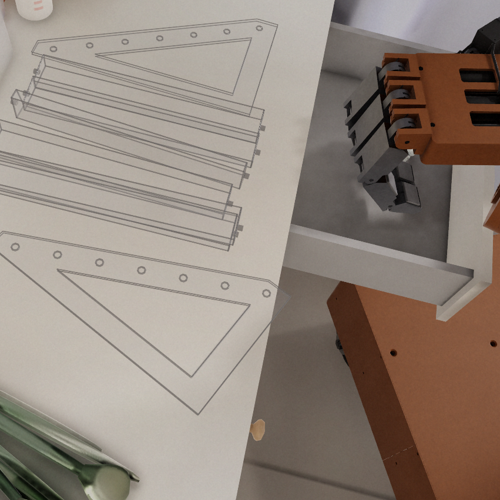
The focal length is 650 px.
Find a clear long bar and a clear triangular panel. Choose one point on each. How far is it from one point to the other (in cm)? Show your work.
Clear long bar: at (113, 202), depth ≈ 64.2 cm
Clear triangular panel: at (48, 261), depth ≈ 61.8 cm
Offset across the image ≈ 8.1 cm
Depth offset = 64.2 - 61.8 = 2.4 cm
Total distance = sqrt(offset across the image^2 + depth offset^2) = sqrt(8.1^2 + 2.4^2) = 8.4 cm
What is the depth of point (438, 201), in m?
0.832
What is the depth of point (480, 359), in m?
1.076
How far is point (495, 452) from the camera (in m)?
1.008
